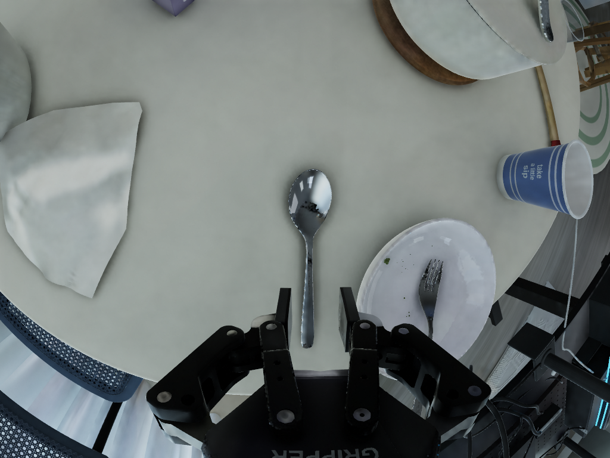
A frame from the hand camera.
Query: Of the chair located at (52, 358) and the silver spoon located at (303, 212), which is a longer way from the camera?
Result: the chair
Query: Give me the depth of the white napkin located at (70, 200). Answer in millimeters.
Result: 222 millimetres
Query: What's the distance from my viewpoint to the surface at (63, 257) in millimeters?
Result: 231 millimetres
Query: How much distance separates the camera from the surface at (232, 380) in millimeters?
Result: 136 millimetres
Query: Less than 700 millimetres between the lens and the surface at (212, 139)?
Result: yes
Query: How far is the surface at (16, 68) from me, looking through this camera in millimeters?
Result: 169 millimetres
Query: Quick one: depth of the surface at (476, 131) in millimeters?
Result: 334 millimetres
